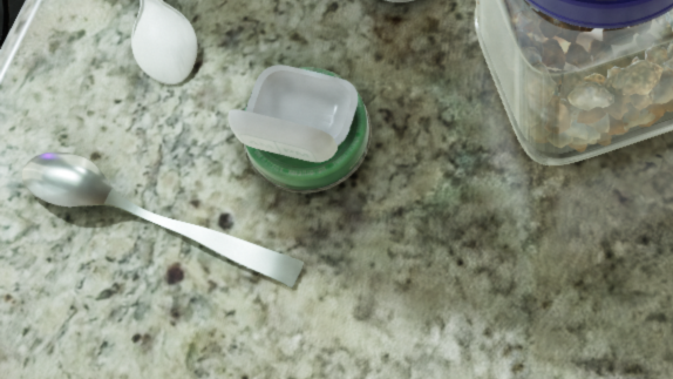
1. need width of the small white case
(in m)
0.06 meters
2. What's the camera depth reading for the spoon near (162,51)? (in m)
1.25 meters
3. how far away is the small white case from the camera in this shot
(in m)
1.16 meters
